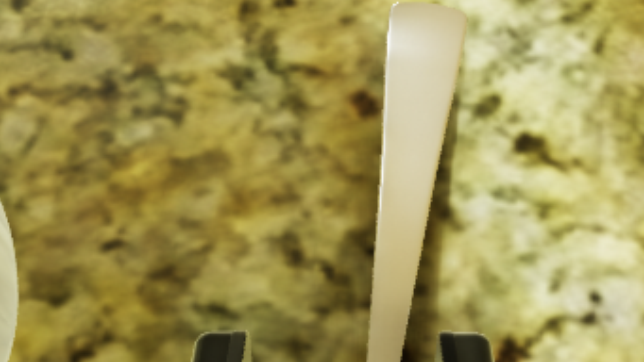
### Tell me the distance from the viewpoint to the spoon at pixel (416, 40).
174 mm.

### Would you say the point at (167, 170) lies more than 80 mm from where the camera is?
Yes.

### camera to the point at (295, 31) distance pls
178 mm.

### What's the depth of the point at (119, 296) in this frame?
160 mm.

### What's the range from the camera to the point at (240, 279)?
161 mm.

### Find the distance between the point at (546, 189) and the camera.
164 mm.

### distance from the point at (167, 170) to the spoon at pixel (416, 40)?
55 mm.

